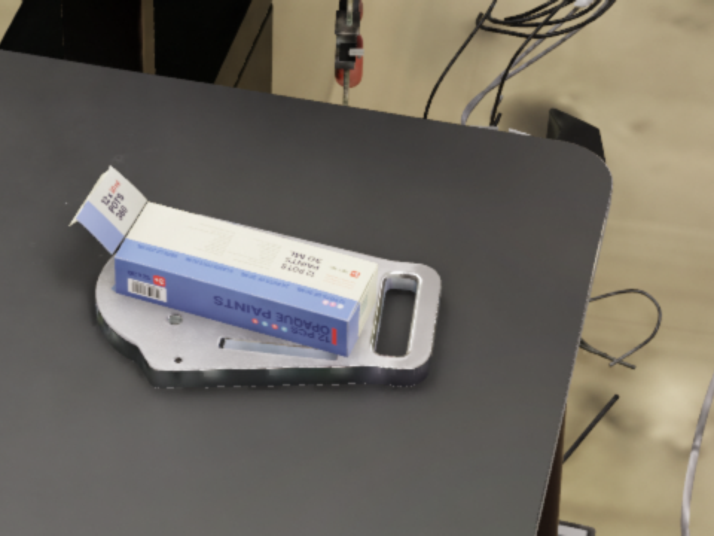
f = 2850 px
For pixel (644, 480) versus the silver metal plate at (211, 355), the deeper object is pixel (644, 480).
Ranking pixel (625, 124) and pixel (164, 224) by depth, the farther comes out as pixel (625, 124).
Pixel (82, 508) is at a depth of 2.21 m.
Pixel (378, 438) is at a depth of 2.28 m.
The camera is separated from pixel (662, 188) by 3.66 m.
